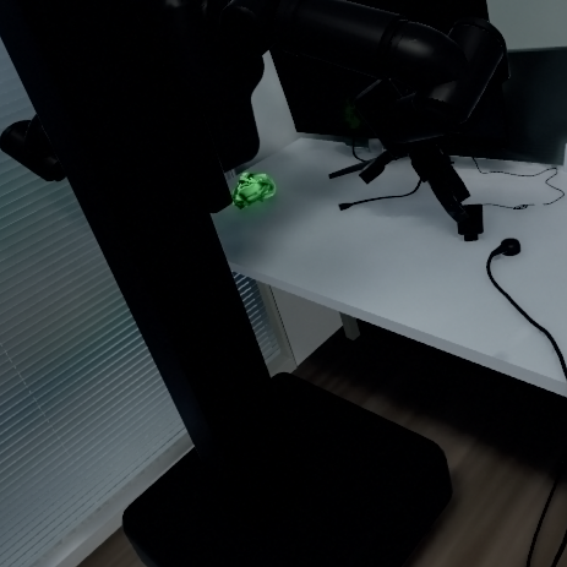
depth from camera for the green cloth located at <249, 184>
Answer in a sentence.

The camera is 1.52 metres from the green cloth located at <249, 184>.

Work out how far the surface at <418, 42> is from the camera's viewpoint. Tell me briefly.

Maybe 0.72 metres.

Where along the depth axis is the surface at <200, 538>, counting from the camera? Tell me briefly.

1.39 metres, roughly.

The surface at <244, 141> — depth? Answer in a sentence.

I'd say 1.06 metres.

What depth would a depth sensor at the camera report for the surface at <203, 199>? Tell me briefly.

1.05 metres from the camera.

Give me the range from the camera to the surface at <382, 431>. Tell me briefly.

1.49 metres or so.

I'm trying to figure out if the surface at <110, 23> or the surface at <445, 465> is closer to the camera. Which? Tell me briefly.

Closer: the surface at <110, 23>

